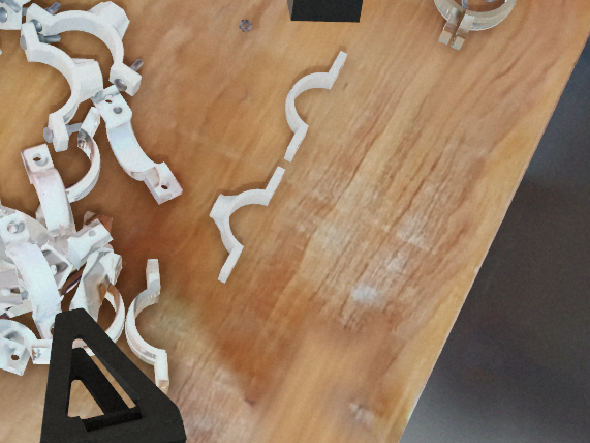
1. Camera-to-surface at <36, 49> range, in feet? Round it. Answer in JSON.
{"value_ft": 4}
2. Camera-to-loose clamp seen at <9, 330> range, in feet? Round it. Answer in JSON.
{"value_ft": 4}
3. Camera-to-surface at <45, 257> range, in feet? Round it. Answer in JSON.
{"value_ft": 4}
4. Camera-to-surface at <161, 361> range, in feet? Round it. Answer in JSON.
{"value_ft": 4}
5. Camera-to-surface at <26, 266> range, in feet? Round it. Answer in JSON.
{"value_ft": 4}
